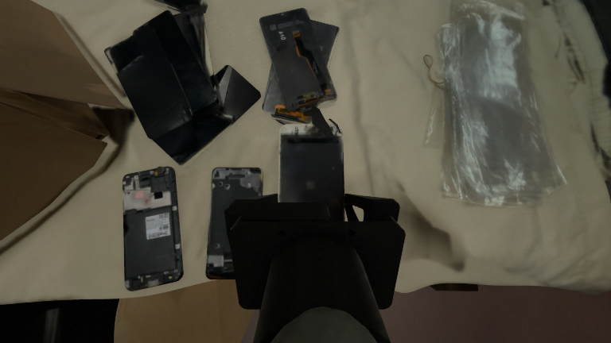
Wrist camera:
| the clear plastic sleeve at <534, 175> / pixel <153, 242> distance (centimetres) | 50.7 |
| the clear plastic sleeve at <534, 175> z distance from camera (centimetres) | 23.7 |
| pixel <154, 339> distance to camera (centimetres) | 48.6 |
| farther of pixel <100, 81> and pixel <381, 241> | pixel <100, 81> |
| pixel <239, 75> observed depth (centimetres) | 26.4 |
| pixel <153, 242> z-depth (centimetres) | 23.5 |
